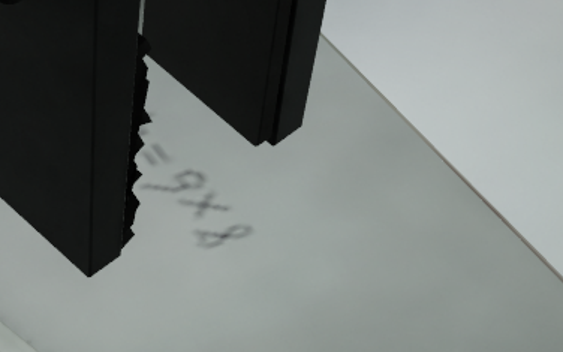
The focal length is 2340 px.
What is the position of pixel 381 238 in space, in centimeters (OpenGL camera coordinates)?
(1.9, -1.2, -43.8)

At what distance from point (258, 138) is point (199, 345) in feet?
0.211

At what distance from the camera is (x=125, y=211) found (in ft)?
1.135

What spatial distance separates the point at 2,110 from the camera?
338mm

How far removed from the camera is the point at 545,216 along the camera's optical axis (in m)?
0.442

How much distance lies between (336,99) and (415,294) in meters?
0.063

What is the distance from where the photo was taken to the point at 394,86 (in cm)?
47.7

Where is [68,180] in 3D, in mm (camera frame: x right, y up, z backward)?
(-31, -1, -335)

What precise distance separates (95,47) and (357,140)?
0.530ft

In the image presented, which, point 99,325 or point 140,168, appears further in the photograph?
point 140,168

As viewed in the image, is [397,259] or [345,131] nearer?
[397,259]

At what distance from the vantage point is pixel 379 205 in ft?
1.463

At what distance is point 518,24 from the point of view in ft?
1.618

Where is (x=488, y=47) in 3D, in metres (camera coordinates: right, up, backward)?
(0.043, 0.027, -0.487)

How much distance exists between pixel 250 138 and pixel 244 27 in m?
0.023

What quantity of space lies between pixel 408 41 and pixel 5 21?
180 millimetres

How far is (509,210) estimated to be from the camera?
44.4 cm

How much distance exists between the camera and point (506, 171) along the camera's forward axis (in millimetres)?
453

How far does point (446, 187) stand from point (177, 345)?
6.6 cm

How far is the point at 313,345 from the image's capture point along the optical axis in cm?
41.5
